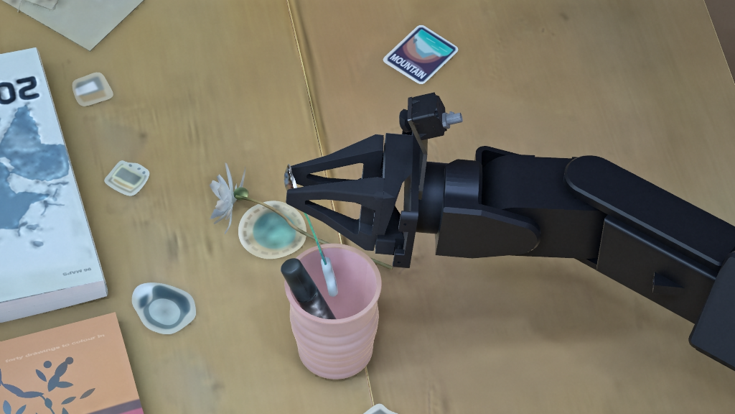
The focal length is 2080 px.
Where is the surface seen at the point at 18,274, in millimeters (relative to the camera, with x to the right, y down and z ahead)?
(-302, 58, 1801)

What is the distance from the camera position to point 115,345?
1.778m

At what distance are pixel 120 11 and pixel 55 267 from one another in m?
0.326

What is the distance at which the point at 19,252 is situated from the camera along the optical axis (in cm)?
181.5

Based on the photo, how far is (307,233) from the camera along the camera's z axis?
186.3 cm

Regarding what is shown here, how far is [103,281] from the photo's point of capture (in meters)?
1.802

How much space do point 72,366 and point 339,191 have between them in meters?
0.309

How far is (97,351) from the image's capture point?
177.3cm

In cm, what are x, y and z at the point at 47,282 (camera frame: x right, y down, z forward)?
(-27.7, 6.5, 179.7)

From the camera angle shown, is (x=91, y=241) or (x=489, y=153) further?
(x=91, y=241)

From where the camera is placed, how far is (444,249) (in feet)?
5.383

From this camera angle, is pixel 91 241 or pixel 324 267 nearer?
pixel 324 267

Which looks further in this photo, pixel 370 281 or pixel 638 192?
pixel 370 281

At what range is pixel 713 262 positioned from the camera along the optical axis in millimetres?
1570

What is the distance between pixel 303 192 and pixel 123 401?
26.0 cm

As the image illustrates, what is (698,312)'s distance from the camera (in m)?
1.604

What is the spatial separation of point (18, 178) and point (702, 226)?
63.2cm

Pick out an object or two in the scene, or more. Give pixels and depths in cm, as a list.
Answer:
- white flower (242, 194): 187.5 cm
- blue grey oval sticker (164, 302): 182.4 cm
- small sticker (86, 86): 196.8 cm
